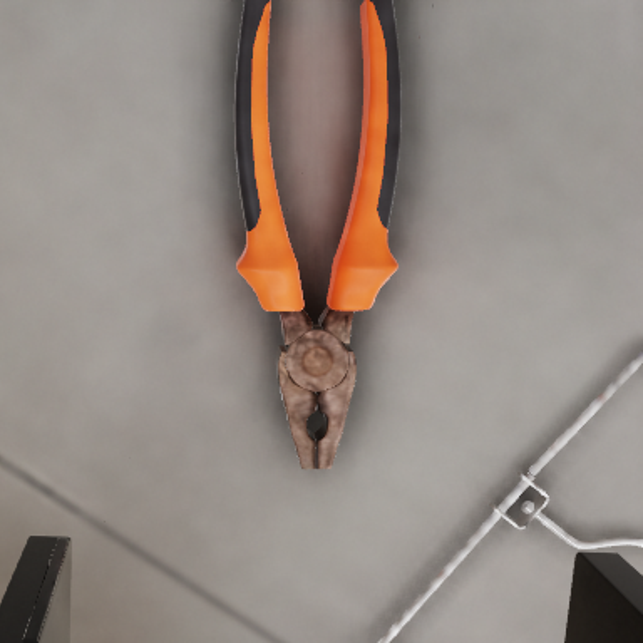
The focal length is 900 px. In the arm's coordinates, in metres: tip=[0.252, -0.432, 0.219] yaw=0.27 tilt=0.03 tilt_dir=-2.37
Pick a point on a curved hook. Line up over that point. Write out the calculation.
Curved hook: at (523, 518)
Going straight down, the gripper lands at: (268, 369)
Gap right in the picture ≈ 0.091 m
Gap up in the picture ≈ -0.048 m
Picture right, in the arm's axes = (cos(yaw), sin(yaw)) = (cos(0.27), sin(0.27)) = (0.964, 0.267)
Picture up, in the arm's axes = (-sin(yaw), cos(yaw)) = (-0.267, 0.964)
Move = gap right × picture right + gap up × picture up = 0.091 × (0.964, 0.267) + (-0.048) × (-0.267, 0.964) = (0.101, -0.022) m
Target = tip + move = (0.252, -0.432) + (0.101, -0.022) = (0.353, -0.454) m
Distance to move = √(0.101² + (-0.022)²) = 0.103 m
Lined up before moving (within 0.02 m)? 0.103 ≥ 0.02, so no
